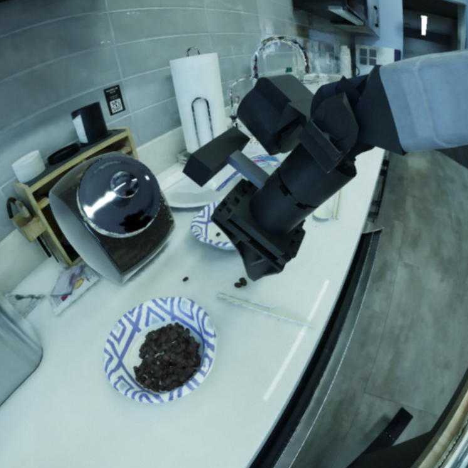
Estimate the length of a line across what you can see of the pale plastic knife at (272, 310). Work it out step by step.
Actual span ≈ 14.3 cm
Edges: (216, 294), (311, 321)
Span in pixels = √((311 - 216)² + (321 - 294)²) = 99 px
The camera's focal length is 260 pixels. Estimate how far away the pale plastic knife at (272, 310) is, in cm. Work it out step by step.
Depth = focal length × actual span / span in pixels = 260 × 14.3 / 99 = 37.6 cm
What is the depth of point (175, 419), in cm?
25.6
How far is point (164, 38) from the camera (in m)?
0.60
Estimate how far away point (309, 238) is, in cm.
46.4
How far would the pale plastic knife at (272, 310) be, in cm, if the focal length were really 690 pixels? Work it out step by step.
Depth = focal length × actual span / span in pixels = 690 × 14.3 / 99 = 99.7 cm
